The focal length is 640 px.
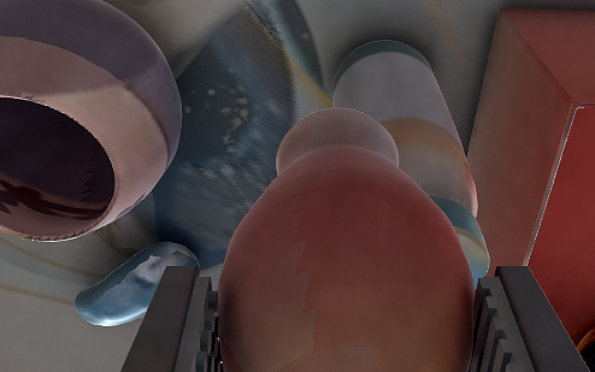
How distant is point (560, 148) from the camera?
0.227 m

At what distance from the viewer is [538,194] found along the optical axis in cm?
24.2

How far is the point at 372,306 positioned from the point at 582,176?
31.7cm

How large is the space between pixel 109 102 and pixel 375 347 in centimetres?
20.0

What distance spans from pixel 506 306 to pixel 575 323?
14.76 inches

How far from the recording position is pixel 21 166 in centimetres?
33.0

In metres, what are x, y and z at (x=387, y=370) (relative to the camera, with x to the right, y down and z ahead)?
(0.012, 0.024, 0.081)

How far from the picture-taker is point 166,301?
8.8 cm

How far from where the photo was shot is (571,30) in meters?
0.285

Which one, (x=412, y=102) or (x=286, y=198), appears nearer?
(x=286, y=198)

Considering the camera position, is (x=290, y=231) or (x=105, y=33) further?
(x=105, y=33)

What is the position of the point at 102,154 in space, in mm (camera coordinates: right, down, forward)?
(-104, -17, 344)

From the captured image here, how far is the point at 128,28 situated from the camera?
0.282 meters

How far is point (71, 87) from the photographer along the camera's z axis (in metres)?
0.246

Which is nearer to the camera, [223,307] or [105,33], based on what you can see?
[223,307]

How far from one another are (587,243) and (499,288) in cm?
33.0

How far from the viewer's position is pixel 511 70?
287 millimetres

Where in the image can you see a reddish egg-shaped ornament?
(347, 347)
